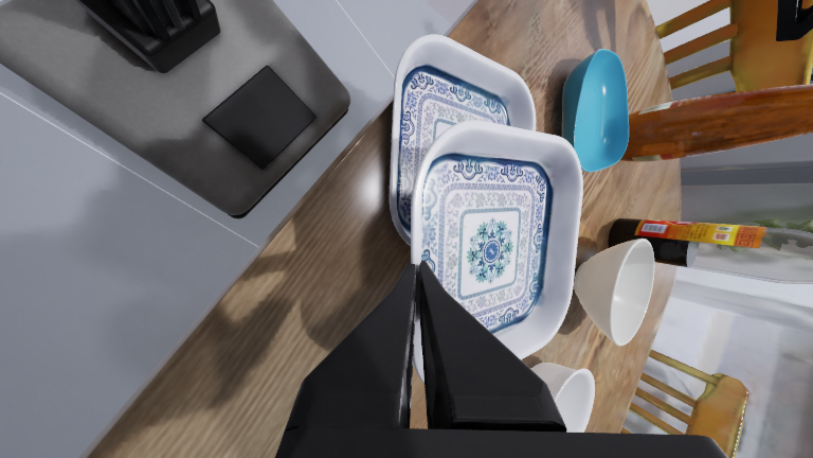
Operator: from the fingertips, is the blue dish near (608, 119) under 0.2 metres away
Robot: no
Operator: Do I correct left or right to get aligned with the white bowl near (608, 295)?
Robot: right
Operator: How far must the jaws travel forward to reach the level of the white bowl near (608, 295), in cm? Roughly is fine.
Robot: roughly 11 centimetres
